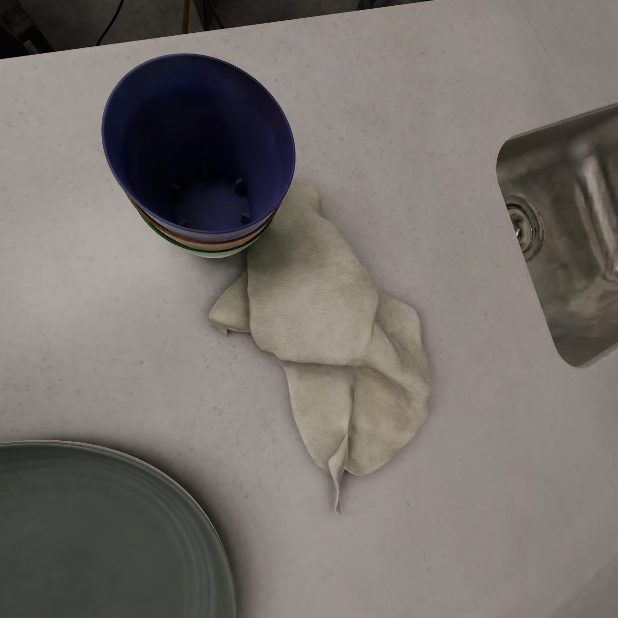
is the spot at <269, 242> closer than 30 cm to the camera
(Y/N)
Y

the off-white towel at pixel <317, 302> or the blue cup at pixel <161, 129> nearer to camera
the blue cup

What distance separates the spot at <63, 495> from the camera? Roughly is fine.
approx. 20 cm

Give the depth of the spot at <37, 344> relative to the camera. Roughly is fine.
approx. 20 cm

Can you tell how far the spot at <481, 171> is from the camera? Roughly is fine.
approx. 31 cm

